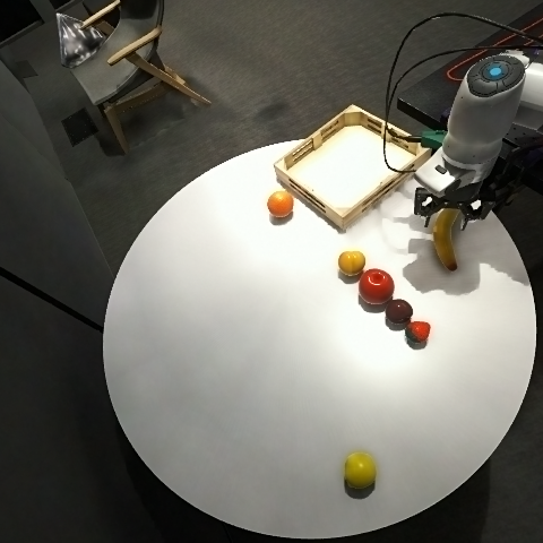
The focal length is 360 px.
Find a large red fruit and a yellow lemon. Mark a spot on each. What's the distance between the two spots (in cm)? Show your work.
Large red fruit: at (376, 283), depth ≈ 74.3 cm
Yellow lemon: at (363, 475), depth ≈ 60.2 cm
Gap in the image plane ≈ 32.5 cm
Depth gap = 74.3 − 60.2 = 14.1 cm
Straight-line distance = √(gap in the image plane² + depth gap²) = √(32.5² + 14.1²) = 35.4 cm
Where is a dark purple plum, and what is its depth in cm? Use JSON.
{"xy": [402, 313], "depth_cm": 72.4}
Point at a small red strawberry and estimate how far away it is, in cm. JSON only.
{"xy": [419, 333], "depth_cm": 70.2}
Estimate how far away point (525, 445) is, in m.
1.192
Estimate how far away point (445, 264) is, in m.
0.776
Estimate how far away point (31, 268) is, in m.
1.192
